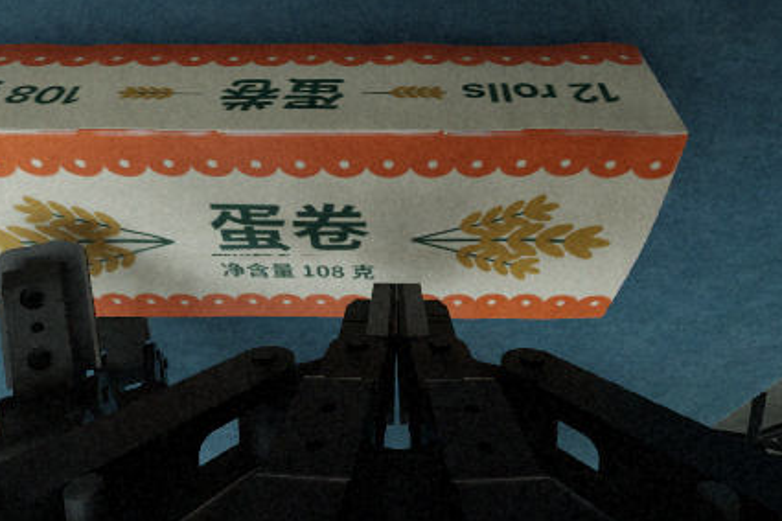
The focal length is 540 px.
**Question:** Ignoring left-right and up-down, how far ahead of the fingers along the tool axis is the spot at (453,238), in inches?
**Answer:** 1.0

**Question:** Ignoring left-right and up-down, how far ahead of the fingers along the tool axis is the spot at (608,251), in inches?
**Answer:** 1.0

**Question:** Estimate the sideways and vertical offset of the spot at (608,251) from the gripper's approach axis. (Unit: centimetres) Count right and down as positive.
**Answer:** (+6.8, -1.4)

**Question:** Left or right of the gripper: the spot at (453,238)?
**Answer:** right

